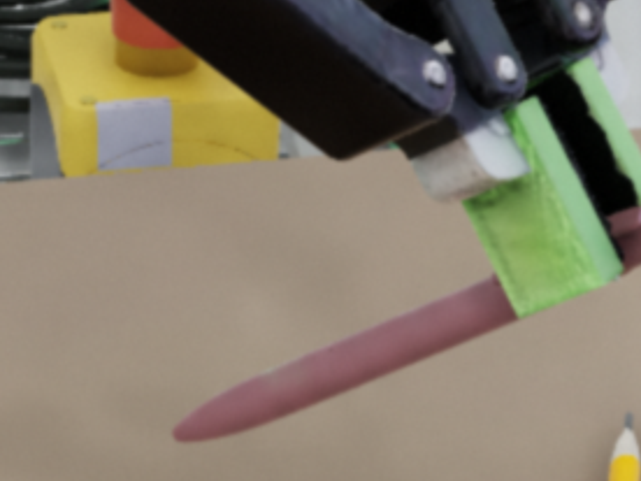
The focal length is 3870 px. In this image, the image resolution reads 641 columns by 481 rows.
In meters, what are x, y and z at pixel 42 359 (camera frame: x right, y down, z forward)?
(-0.071, 0.030, 0.990)

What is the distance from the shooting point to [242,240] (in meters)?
1.049

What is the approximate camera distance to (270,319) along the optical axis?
1.011 meters

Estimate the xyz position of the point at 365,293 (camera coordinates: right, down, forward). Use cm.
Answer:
(1.2, 1.4, 102.4)

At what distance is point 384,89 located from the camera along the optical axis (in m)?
0.683

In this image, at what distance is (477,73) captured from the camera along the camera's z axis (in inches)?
27.58

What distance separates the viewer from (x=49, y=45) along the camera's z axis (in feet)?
4.334

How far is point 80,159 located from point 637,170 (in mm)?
577

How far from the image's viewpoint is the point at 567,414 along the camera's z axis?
0.971 meters

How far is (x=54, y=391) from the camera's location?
0.976m

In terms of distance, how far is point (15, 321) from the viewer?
100.7 cm

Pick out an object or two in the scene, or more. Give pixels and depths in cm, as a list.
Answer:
- dusky pink pen (365, 365): 76.6 cm

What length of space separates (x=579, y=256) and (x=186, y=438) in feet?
0.424

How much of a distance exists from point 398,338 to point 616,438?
213 millimetres
